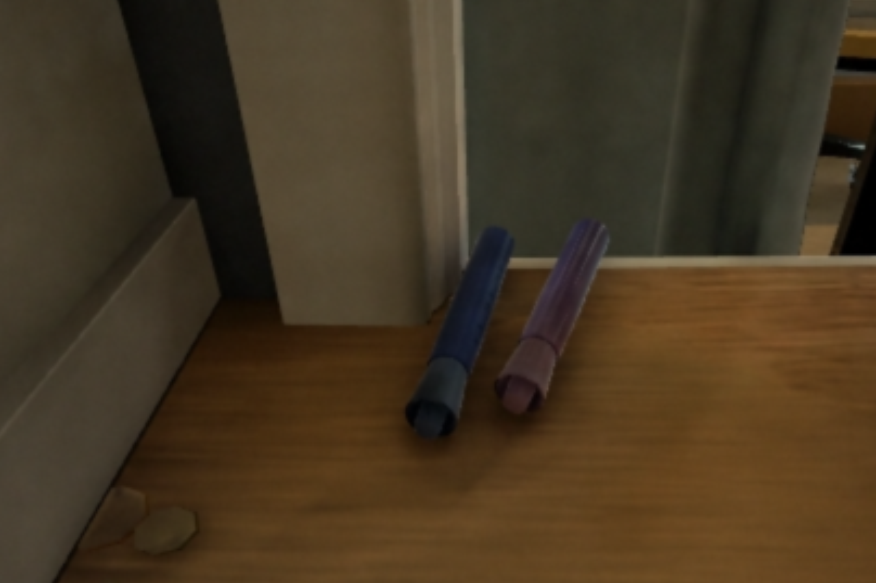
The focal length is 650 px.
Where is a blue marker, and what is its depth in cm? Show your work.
Location: (471, 287)
Endpoints: (453, 292), (494, 308)
Apparent span = sqrt((494 - 453)^2 + (308 - 292)^2) = 44 px
Actual span: about 1.8 cm
Depth = focal length * actual span / apparent span = 650 * 1.8 / 44 = 26.6 cm
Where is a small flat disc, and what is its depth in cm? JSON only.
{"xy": [150, 536], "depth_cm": 19.1}
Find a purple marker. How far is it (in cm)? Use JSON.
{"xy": [549, 308], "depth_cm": 25.6}
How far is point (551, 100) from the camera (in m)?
0.413
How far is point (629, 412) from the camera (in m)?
0.233
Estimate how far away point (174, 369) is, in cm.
25.0
